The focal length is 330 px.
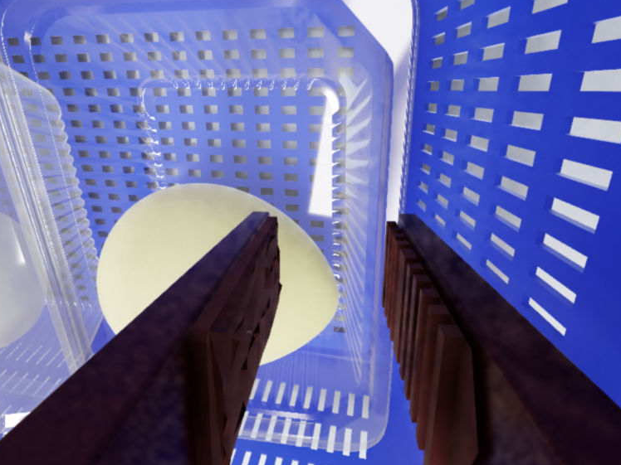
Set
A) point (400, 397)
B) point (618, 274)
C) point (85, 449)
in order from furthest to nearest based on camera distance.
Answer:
point (400, 397) > point (618, 274) > point (85, 449)

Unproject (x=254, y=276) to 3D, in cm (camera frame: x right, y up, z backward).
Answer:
(-0.9, -0.7, -5.3)

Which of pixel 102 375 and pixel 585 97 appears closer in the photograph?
pixel 102 375

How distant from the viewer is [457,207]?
0.097m

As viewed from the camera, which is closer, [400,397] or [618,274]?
[618,274]

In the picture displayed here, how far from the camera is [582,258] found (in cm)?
14.6

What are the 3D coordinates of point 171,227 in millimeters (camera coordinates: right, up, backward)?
(-44, 2, -108)

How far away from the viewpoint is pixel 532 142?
6.4cm

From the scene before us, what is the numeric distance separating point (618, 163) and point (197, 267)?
63 mm

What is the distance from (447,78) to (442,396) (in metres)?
0.094

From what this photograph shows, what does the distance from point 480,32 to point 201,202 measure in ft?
0.313

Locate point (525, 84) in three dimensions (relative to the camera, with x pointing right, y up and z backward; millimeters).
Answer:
(84, 58, -124)

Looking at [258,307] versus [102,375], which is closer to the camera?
[102,375]

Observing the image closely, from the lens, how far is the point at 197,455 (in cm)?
3.9

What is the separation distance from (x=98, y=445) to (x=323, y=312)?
10.3 centimetres

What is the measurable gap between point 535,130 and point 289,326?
0.090 m

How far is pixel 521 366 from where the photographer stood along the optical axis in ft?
0.095

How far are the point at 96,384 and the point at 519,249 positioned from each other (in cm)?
7.5

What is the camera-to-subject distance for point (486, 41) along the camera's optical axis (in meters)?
0.077

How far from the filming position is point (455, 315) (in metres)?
0.040

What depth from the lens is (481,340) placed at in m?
0.033

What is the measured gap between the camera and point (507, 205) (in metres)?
0.073

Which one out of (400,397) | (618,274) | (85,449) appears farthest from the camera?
(400,397)
